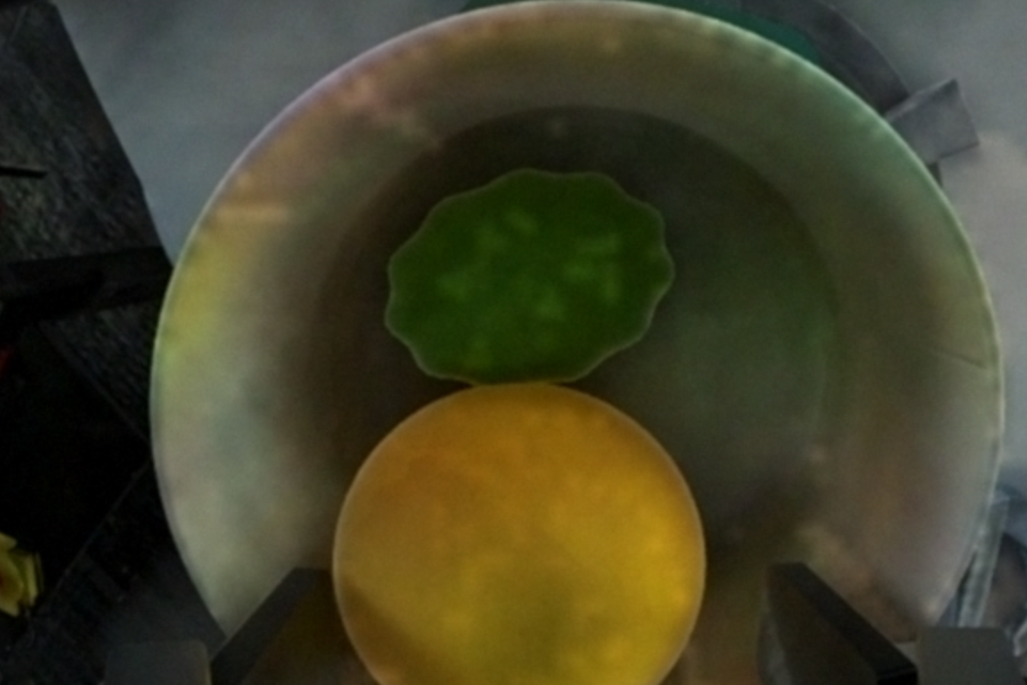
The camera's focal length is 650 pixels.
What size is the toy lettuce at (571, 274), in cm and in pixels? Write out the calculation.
Actual span ≈ 4.8 cm
Edge pixels: (390, 283), (673, 269)
Apparent span = √((673 - 390)² + (283 - 269)²) = 283 px
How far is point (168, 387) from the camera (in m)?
0.084
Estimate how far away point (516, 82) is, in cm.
9.9
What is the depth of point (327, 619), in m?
0.089
